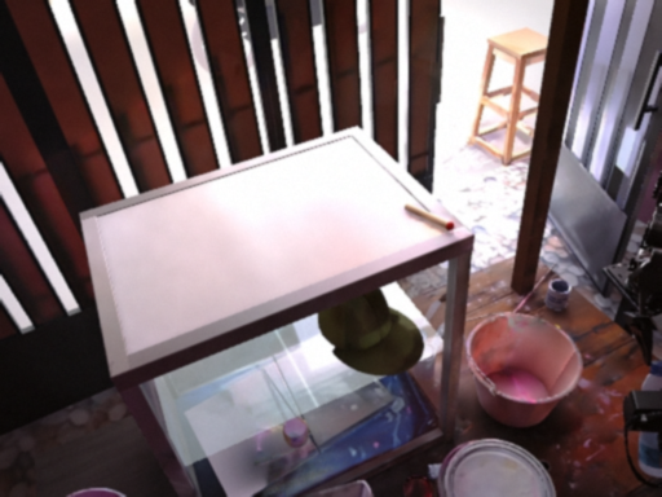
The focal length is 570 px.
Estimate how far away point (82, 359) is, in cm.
211.6
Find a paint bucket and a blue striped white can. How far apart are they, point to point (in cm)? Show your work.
Paint bucket: at (506, 363), depth ≈ 138.6 cm
Blue striped white can: at (556, 302), depth ≈ 150.8 cm
Difference across the image ≈ 22.0 cm
Depth difference = 150.8 - 138.6 = 12.2 cm
Straight-line distance = sqrt(difference across the image^2 + depth difference^2) = sqrt(22.0^2 + 12.2^2) = 25.2 cm
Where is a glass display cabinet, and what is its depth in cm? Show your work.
Location: (215, 311)
Edges: (112, 380), (470, 268)
Apparent size = sqrt((470 - 112)^2 + (380 - 268)^2) = 375 px
Real size ≈ 55.8 cm
Depth = focal length * real size / apparent size = 570 * 55.8 / 375 = 84.8 cm
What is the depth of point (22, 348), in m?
1.969
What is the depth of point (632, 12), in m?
1.938
